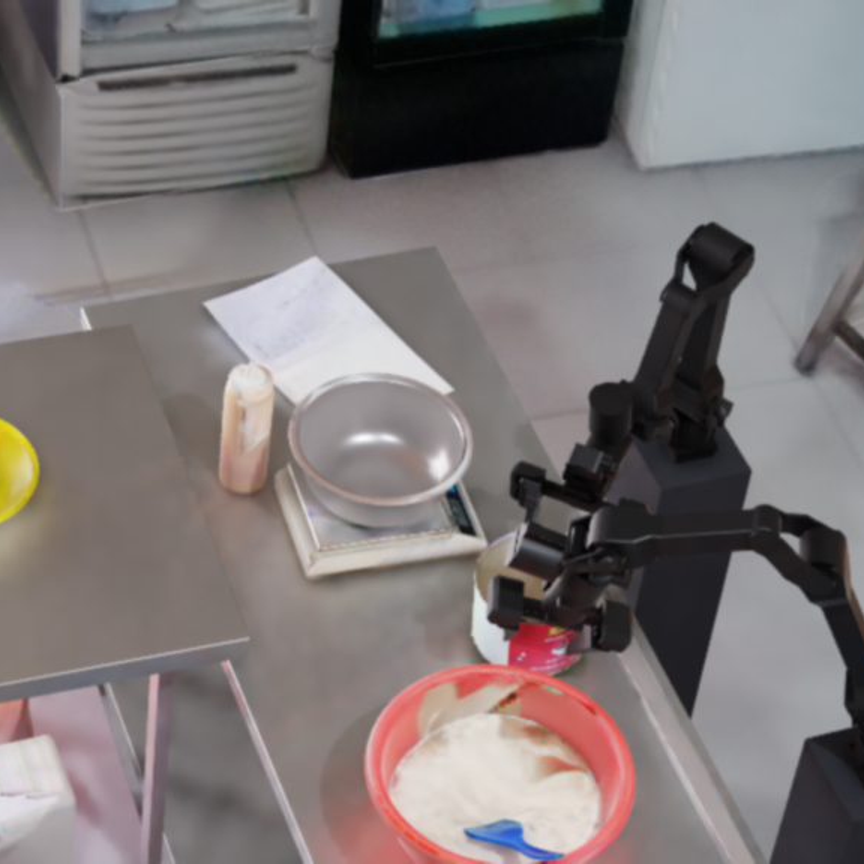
To fit around the steel mixing bowl at (x=365, y=431), the fingers should spread 0.23 metres.
Seen from the camera, the red plastic bowl at (x=560, y=711) lies at a depth of 3.80 metres.
Seen from the camera, the blue spatula lies at a depth of 3.66 metres.
